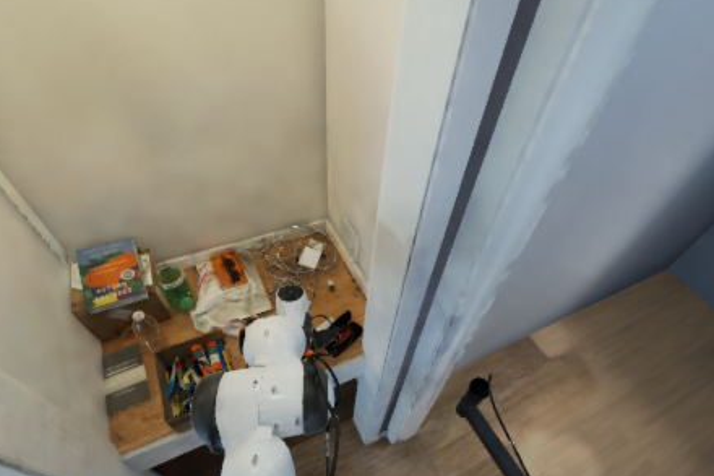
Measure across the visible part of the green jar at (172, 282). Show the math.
Actual size ~ 17.2 cm
Endpoints: (164, 266), (187, 311)
Size in pixels = sqrt((187 - 164)**2 + (311 - 266)**2) = 51 px
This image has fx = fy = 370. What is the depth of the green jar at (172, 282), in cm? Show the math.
Depth = focal length * actual size / size in pixels = 370 * 17.2 / 51 = 124.8 cm
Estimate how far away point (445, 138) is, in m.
0.550
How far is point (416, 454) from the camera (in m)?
1.799
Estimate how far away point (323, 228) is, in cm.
163.6
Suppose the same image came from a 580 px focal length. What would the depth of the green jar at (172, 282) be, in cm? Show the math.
Depth = focal length * actual size / size in pixels = 580 * 17.2 / 51 = 195.6 cm
